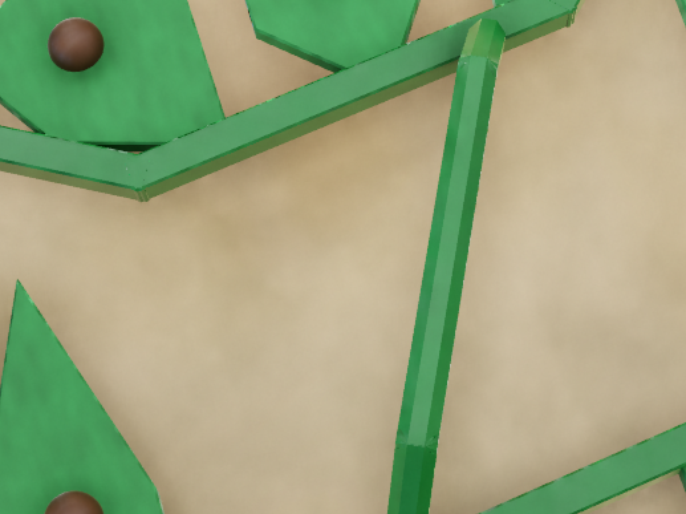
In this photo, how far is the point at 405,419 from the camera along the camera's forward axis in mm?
211

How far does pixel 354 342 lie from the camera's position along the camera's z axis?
0.27 meters

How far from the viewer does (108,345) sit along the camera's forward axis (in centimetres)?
27.3

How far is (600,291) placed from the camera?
0.27 m

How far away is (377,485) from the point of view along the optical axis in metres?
0.27

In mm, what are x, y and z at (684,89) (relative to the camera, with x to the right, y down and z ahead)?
(49, -24, 281)

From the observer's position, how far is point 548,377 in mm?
270

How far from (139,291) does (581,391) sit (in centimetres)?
6.2

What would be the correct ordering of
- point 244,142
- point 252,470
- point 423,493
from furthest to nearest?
point 252,470
point 244,142
point 423,493

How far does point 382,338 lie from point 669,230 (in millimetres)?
43

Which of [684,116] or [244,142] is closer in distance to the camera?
[244,142]

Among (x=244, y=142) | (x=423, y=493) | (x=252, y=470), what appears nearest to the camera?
(x=423, y=493)

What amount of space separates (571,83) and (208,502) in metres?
0.08

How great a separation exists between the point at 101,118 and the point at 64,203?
41mm

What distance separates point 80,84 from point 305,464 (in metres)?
0.06

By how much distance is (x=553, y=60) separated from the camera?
28.4 cm

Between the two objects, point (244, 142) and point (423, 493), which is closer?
point (423, 493)

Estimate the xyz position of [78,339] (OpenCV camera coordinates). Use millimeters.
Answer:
(-36, 11, 274)

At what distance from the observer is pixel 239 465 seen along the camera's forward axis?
268mm

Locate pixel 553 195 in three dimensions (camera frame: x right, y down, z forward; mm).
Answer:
(30, -9, 277)

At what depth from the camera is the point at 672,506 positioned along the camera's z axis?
26.4 cm

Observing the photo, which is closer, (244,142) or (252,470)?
(244,142)

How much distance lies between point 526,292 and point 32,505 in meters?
0.08
